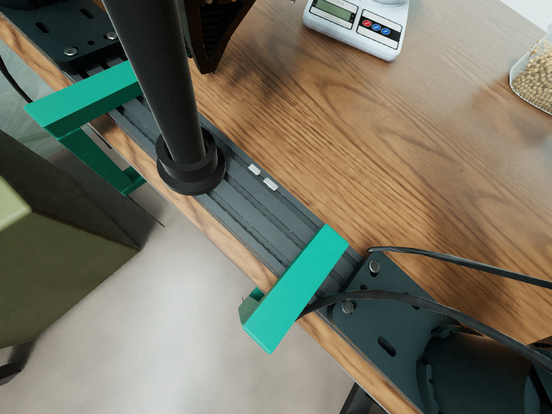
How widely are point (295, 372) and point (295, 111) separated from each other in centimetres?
91.4

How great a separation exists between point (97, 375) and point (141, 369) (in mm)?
129

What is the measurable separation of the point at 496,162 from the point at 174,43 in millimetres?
403

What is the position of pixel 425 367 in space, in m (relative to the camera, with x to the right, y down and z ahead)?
(0.100, 0.108, 0.143)

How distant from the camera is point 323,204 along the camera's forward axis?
219mm

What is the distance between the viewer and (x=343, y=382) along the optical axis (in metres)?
0.813

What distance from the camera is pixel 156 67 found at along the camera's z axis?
89 mm

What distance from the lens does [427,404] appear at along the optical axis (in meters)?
0.139

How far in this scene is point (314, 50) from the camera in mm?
303

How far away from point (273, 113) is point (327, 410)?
101.8 cm

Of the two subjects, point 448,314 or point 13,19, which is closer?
point 448,314

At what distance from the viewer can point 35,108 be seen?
16.1 cm

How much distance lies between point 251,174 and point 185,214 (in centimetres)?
6.9

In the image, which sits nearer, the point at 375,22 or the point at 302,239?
the point at 302,239

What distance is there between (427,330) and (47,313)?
0.970m

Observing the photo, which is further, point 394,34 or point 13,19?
point 394,34

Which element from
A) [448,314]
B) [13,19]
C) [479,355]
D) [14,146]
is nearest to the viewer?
[448,314]

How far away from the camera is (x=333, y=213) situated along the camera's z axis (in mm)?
218

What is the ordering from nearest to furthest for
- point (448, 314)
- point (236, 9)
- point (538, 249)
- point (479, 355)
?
point (448, 314) < point (479, 355) < point (236, 9) < point (538, 249)

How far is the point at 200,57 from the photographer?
18.2 cm

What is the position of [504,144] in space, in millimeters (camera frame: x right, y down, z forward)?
(333, -92, 310)

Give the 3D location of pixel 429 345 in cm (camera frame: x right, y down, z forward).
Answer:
(11.1, 10.0, 15.3)

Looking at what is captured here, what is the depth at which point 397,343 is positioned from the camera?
0.152 m
